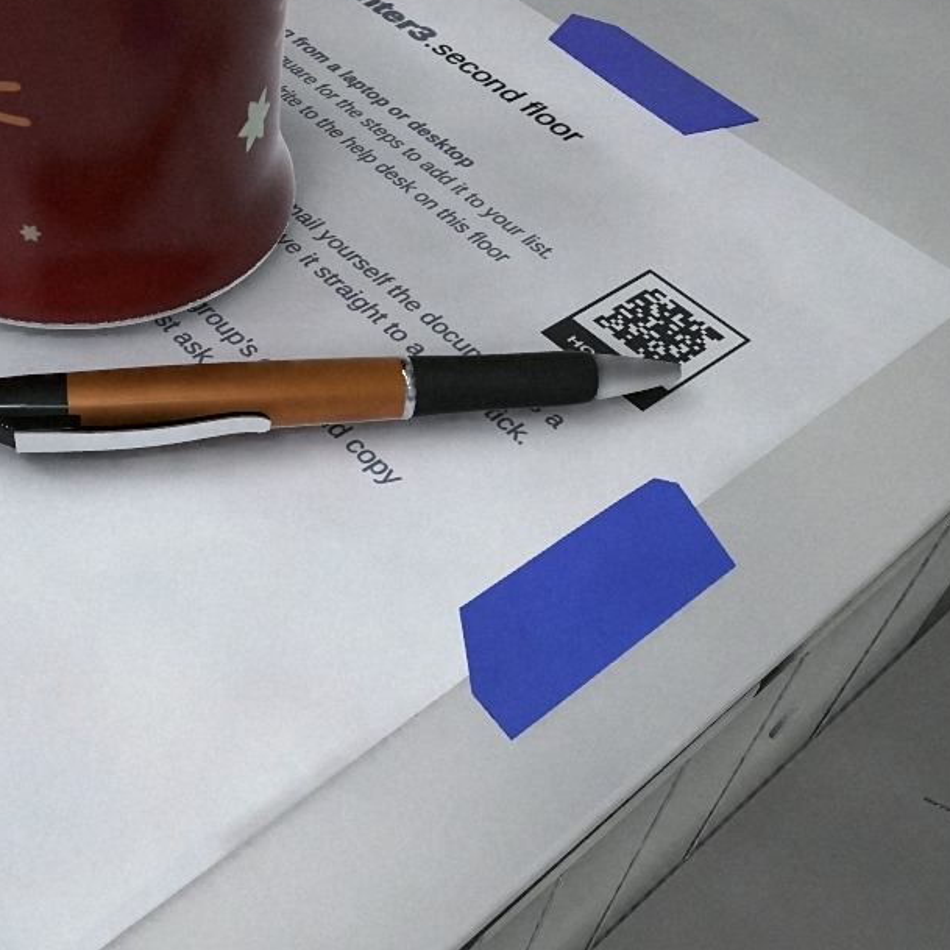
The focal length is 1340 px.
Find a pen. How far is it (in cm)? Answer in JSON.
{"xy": [239, 395], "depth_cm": 23.9}
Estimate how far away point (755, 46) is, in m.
0.360
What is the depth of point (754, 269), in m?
0.296
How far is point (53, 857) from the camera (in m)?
0.191
